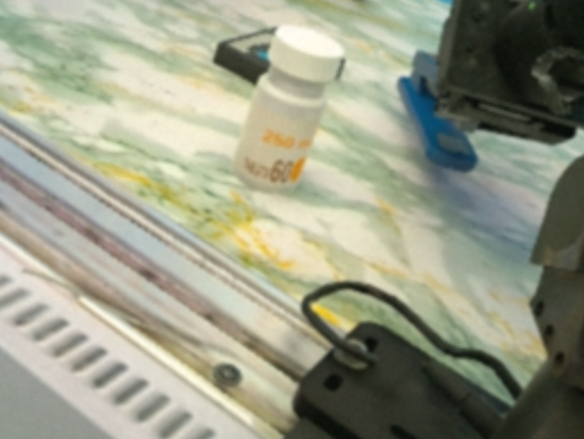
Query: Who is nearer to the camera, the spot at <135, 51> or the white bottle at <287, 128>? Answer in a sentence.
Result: Looking at the spot at <135, 51> and the white bottle at <287, 128>, the camera sits closer to the white bottle at <287, 128>.
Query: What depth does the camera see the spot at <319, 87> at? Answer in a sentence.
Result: From the lens, the spot at <319, 87> is about 43.2 cm away.
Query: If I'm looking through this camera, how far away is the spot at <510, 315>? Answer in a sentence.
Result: The depth of the spot at <510, 315> is 43.1 cm.
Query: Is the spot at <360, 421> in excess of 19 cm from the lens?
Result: Yep
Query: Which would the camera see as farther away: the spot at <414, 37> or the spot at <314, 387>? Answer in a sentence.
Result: Of the spot at <414, 37> and the spot at <314, 387>, the more remote from the camera is the spot at <414, 37>.
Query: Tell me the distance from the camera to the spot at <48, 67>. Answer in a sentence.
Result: The camera is separated from the spot at <48, 67> by 50.7 cm.
